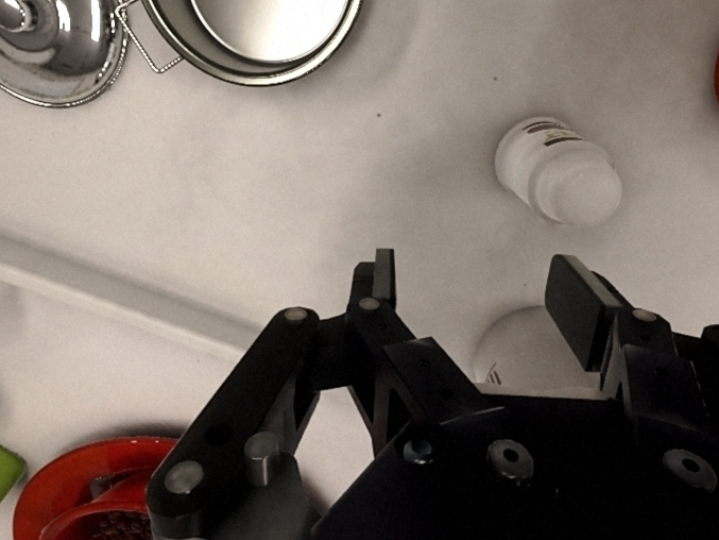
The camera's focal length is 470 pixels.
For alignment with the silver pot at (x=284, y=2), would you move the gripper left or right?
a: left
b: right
a
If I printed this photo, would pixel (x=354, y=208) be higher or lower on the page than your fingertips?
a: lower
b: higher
b
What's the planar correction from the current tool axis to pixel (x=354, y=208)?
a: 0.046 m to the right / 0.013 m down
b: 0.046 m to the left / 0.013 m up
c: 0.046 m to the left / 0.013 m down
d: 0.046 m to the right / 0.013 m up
c
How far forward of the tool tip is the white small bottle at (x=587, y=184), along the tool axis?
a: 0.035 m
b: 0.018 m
a
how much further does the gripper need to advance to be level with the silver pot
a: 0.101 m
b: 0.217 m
a
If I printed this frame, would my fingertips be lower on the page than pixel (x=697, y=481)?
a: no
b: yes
a
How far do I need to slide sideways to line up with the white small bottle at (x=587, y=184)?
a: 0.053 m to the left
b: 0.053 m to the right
b
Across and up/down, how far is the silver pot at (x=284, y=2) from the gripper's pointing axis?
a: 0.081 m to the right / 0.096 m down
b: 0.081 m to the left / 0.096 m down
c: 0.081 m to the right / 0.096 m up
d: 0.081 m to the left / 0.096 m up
d
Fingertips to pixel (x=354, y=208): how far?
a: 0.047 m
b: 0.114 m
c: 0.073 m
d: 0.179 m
b
